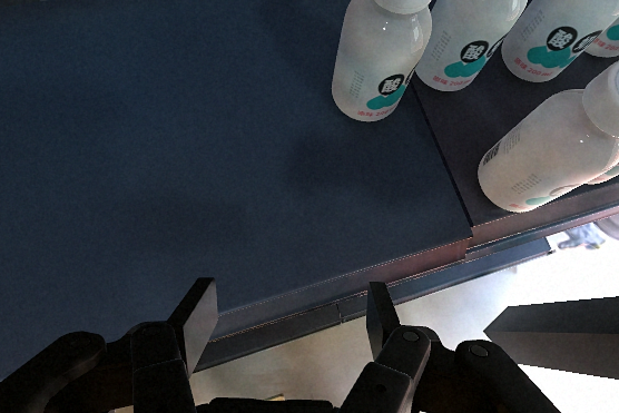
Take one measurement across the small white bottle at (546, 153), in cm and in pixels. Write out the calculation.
Actual span ~ 5.7 cm
Edge pixels: (518, 122), (576, 187)
Span in pixels = sqrt((576 - 518)**2 + (187 - 122)**2) = 87 px
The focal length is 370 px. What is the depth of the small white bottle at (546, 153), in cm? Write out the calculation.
Distance = focal length * actual span / span in pixels = 370 * 5.7 / 87 = 24.2 cm
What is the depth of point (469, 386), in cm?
10.4
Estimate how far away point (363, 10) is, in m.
0.23
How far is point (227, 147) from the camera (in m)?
0.30
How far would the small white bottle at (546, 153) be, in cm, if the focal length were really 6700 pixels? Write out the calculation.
Distance = focal length * actual span / span in pixels = 6700 * 5.7 / 87 = 439.0 cm
